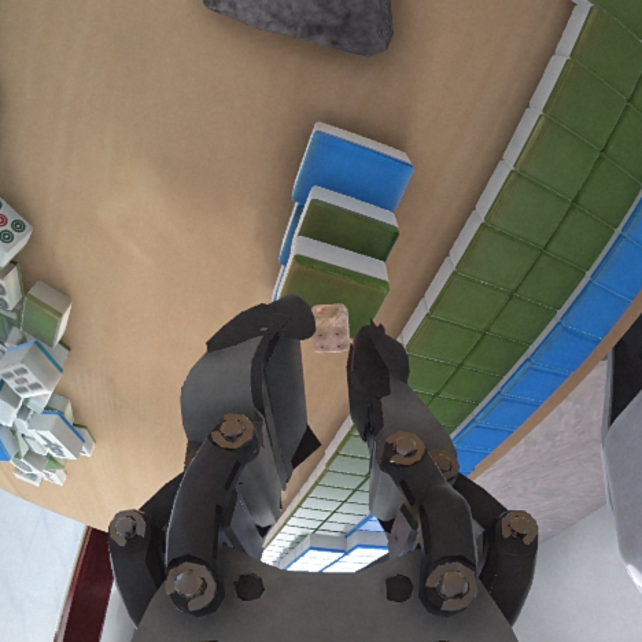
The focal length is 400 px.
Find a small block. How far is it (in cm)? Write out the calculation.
Pixel: (325, 325)
Edge pixels: (330, 304), (330, 352)
Apparent span = 352 − 304 = 48 px
Physical span ≈ 1.5 cm
Depth = focal length × physical span / apparent span = 400 × 1.5 / 48 = 12.5 cm
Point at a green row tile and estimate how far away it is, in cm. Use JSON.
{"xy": [572, 239], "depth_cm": 17.0}
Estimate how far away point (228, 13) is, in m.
0.123
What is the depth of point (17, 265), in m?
0.202
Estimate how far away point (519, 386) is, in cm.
23.2
